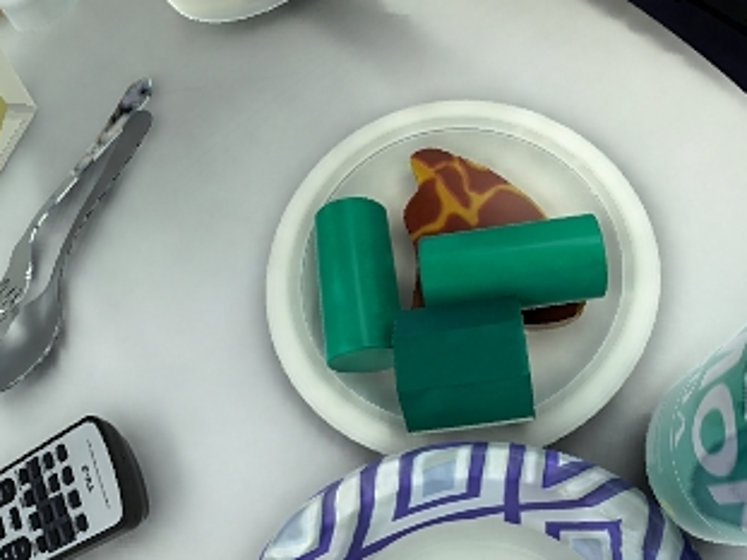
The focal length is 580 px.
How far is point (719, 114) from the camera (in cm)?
24.6
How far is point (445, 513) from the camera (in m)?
0.178
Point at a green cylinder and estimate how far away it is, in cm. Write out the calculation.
Pixel: (534, 255)
Endpoints: (420, 280), (604, 254)
Span in pixels = √((604 - 420)² + (280 - 254)²) = 186 px
Physical span ≈ 6.0 cm
Depth = focal length × physical span / span in pixels = 580 × 6.0 / 186 = 18.7 cm
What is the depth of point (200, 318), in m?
0.239
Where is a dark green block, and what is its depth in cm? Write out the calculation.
Pixel: (433, 361)
Endpoints: (396, 375), (528, 356)
Span in pixels = √((528 - 396)² + (375 - 356)²) = 133 px
Physical span ≈ 3.9 cm
Depth = focal length × physical span / span in pixels = 580 × 3.9 / 133 = 17.0 cm
